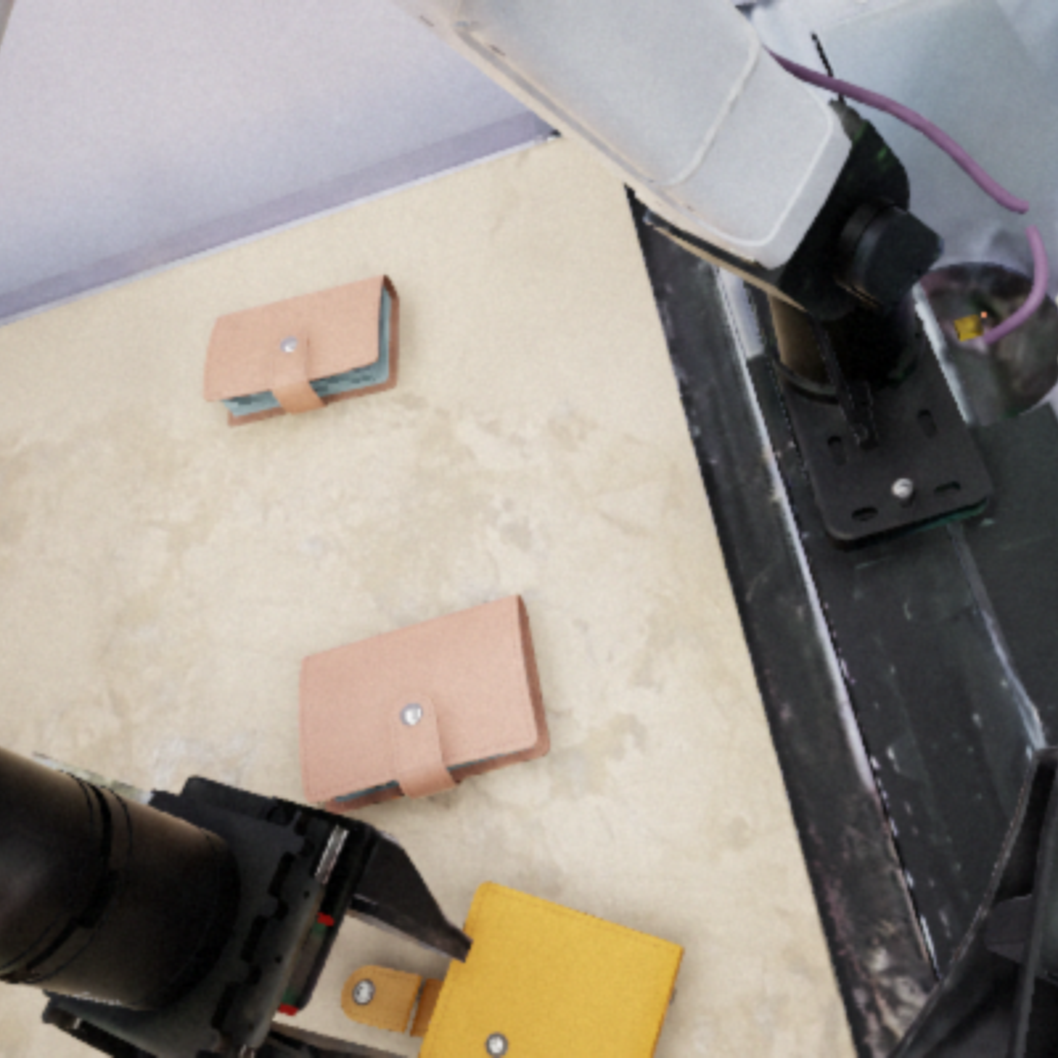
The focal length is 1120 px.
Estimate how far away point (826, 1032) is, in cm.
40.7
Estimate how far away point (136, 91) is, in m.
0.686
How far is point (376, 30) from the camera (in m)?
0.680
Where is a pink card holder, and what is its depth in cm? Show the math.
Pixel: (437, 683)
Endpoints: (299, 746), (538, 673)
Apparent size = √((538 − 299)² + (746 − 673)²) = 250 px
Real size ≈ 11.1 cm
Distance = focal length × real size / apparent size = 1120 × 11.1 / 250 = 49.7 cm
